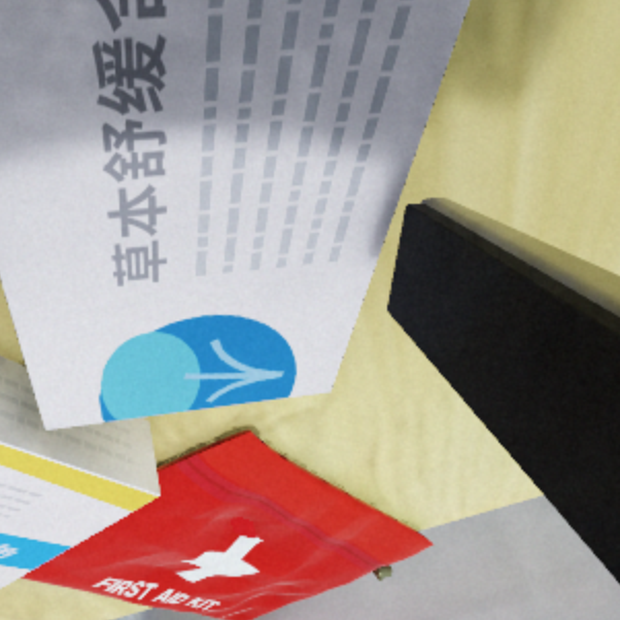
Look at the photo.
Distance, pixel (217,73) to pixel (412,266), in m? Tell me briefly.
=> Around 0.04m.
Using depth, how far is pixel (225,104) from pixel (312,252), in m? Tell me briefly.
=> About 0.04m apart.
Can you tell if pixel (167,421) is more than 0.1m away from the camera?
=> yes
How far from pixel (394,149) is pixel (167,421), in m? Tell me briefly.
=> Straight line: 0.12m.
What is the depth value of pixel (312,252), in m? Tell me briefly.
=> Estimated at 0.11m.
From the camera, how far is pixel (307,289), in m? Answer in a sentence.
=> It's 0.12m away.
